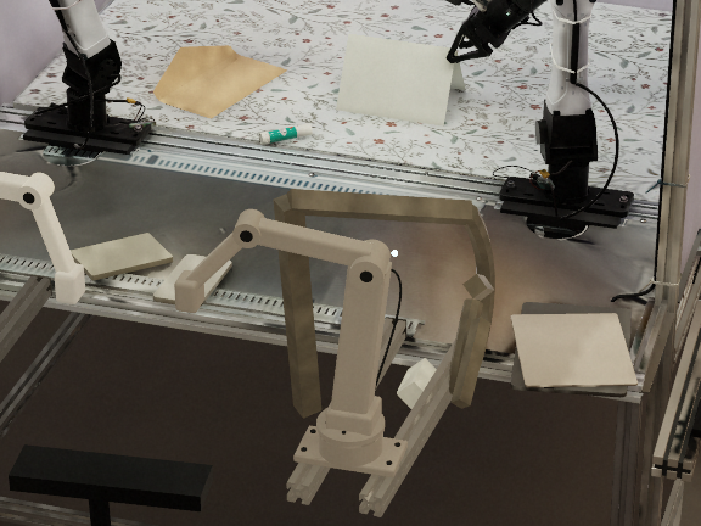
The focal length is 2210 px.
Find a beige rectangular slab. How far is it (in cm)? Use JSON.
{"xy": [150, 253], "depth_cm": 327.7}
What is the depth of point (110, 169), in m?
3.518
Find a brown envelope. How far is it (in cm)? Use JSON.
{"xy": [184, 79], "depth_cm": 377.9}
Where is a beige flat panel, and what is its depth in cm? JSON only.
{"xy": [562, 343], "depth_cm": 305.4}
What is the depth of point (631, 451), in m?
3.048
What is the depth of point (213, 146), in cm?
359.1
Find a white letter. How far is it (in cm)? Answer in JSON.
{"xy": [422, 74], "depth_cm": 366.8}
